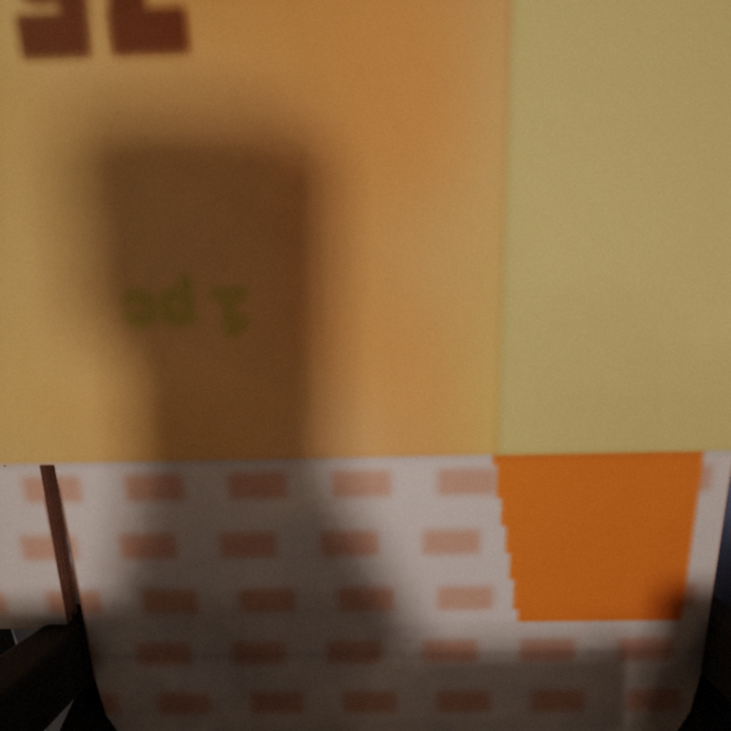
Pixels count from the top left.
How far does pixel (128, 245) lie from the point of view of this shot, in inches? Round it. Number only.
3
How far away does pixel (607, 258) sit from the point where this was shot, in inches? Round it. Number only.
3
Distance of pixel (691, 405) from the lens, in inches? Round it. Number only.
3
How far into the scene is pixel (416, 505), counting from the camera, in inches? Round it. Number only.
3
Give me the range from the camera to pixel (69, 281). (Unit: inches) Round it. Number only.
3
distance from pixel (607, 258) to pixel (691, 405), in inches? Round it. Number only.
1
